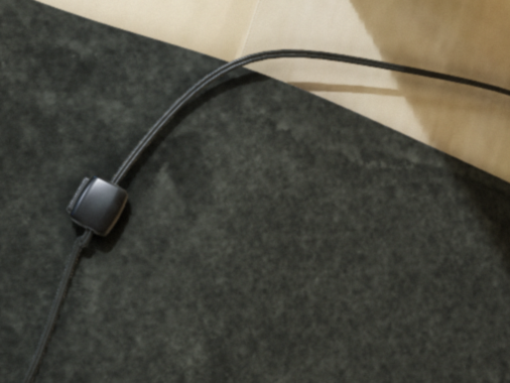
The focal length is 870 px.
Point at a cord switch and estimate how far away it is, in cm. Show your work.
Pixel: (107, 205)
Endpoints: (75, 193), (119, 216)
Span in the image = √((119 - 75)² + (216 - 193)²) = 50 px
Actual span ≈ 2.0 cm
Distance = focal length × actual span / span in the image = 870 × 2.0 / 50 = 34.8 cm
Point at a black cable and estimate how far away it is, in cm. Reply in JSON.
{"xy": [152, 133], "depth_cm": 36.4}
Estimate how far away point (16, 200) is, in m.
0.36
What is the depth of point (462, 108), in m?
0.41
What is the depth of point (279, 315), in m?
0.37
